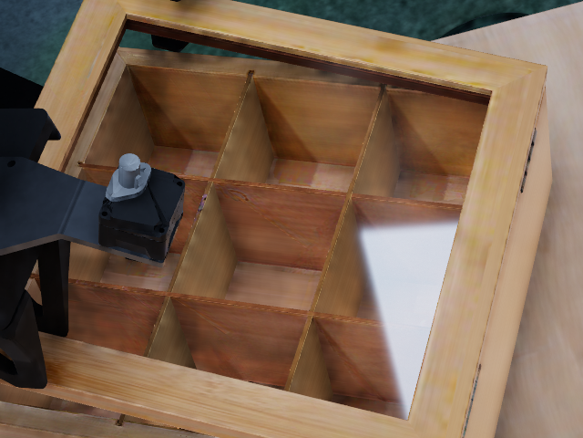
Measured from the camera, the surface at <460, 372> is 719 mm away.
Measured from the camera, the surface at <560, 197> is 877 mm away.
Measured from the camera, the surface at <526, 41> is 948 mm away.
